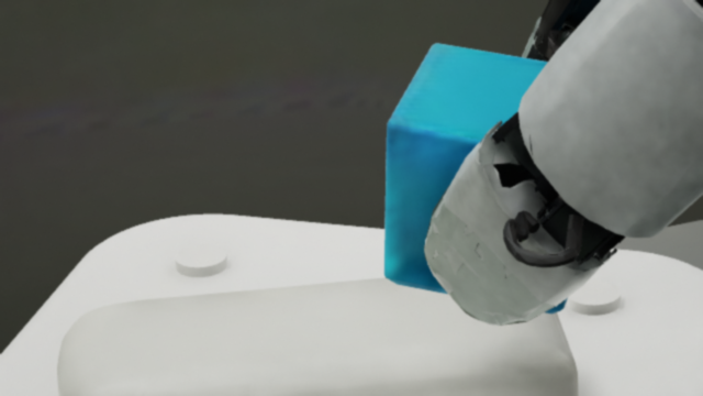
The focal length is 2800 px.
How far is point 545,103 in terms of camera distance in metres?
0.519

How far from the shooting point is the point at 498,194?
535 millimetres

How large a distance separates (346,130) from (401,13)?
2.01 inches

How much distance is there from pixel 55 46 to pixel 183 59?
0.050 m

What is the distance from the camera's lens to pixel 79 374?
0.640 meters

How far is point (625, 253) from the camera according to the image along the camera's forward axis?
0.752 meters

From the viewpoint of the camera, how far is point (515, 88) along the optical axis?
59.0 cm

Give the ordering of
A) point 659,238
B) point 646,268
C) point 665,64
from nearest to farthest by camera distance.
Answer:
point 665,64 → point 646,268 → point 659,238

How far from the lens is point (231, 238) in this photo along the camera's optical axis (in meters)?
0.772

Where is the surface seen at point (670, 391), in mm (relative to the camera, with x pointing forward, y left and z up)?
(683, -78, -47)

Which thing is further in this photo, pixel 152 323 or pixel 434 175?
pixel 152 323

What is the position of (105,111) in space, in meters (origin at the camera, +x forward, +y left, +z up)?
(1.061, 0.093, 0.033)

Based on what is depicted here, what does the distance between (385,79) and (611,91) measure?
0.582 meters

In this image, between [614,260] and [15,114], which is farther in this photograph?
[15,114]

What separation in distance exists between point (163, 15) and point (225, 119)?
0.051 metres

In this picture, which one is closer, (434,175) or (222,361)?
(434,175)

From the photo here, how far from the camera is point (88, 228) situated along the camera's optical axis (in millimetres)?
1078

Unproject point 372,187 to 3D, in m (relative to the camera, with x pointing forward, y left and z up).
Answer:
(1.109, -0.008, 0.004)

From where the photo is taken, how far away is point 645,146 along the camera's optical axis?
0.513 m

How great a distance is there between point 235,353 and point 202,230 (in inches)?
5.48

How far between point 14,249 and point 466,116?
1.698ft

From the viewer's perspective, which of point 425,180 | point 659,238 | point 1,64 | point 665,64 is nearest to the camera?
point 665,64

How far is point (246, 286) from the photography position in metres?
0.744
